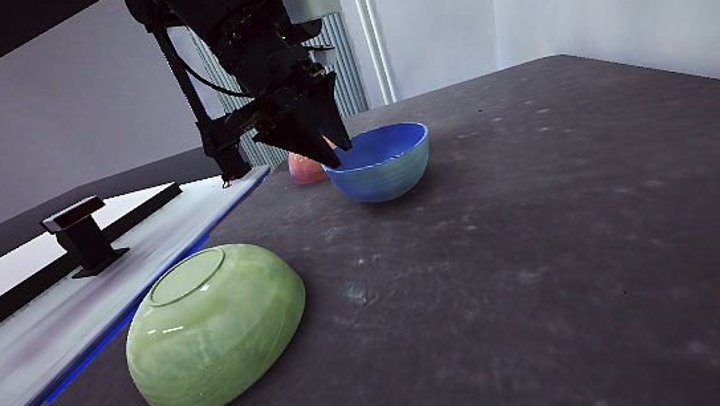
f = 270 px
(1) How far from the camera would you say the blue bowl at (391, 162) is? (in cm)
Solution: 30.0 centimetres
(2) I'd like the distance from the camera to the green bowl at (207, 307). (in cm)
Solution: 20.8 centimetres
(3) Out of the point at (570, 134) and the point at (576, 292), which one is the farther away?
Solution: The point at (570, 134)
(4) So how far away from us is the point at (670, 380) in this picture? (in cm)
Solution: 13.4 centimetres
(5) Which is nearer to the camera, would you say: the point at (440, 96) or the point at (227, 263)?
Solution: The point at (227, 263)
(6) Kindly provide the distance between the green bowl at (207, 307) and the point at (227, 263). (in cm)
Solution: 3.8 centimetres
(7) Distance from the point at (281, 382) to the point at (570, 134)? (in cm)
Solution: 43.2 centimetres
(8) the depth at the point at (281, 382)? (in cm)
Solution: 20.9 centimetres
